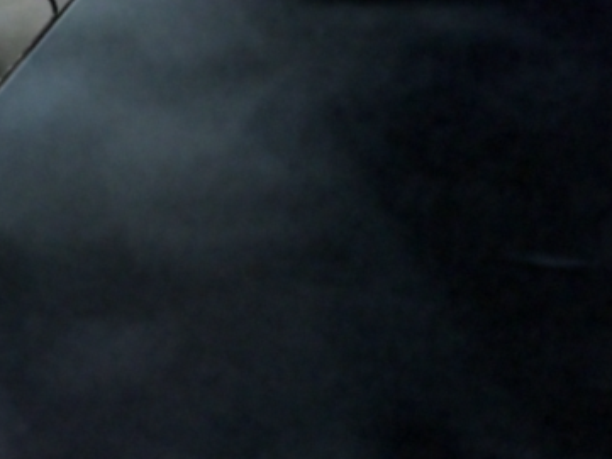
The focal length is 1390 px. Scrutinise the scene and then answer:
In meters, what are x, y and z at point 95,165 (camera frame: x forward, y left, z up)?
(0.397, 0.060, 0.018)

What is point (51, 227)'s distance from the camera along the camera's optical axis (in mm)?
387

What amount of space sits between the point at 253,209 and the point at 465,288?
0.207ft

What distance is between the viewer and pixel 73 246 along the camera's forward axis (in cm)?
38.3

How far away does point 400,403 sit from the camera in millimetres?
357

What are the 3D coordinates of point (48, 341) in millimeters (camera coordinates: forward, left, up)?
(369, 68, -30)

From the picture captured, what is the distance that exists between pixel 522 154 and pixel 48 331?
14.1 centimetres

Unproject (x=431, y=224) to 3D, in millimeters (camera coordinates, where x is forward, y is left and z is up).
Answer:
(384, -35, 1)

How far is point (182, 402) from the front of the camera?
35.9 cm

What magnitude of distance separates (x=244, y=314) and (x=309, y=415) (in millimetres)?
34

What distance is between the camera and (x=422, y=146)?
1.305ft

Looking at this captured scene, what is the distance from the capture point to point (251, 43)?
41.8 centimetres

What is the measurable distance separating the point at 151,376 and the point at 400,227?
80mm

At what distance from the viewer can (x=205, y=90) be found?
0.410m

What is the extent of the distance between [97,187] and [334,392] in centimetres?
9.2

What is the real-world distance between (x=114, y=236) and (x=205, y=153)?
0.120 feet

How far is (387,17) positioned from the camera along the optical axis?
422mm

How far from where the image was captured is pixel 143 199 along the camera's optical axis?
0.391m
